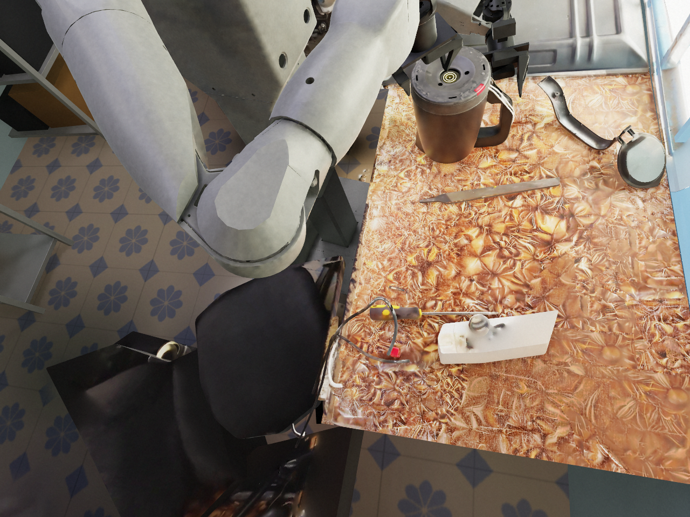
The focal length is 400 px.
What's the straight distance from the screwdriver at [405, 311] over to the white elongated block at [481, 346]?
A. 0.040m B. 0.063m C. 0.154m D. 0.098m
C
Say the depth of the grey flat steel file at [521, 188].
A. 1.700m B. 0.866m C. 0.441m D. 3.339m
B
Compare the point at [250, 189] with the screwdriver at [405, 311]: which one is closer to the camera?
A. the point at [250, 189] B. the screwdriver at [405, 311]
A
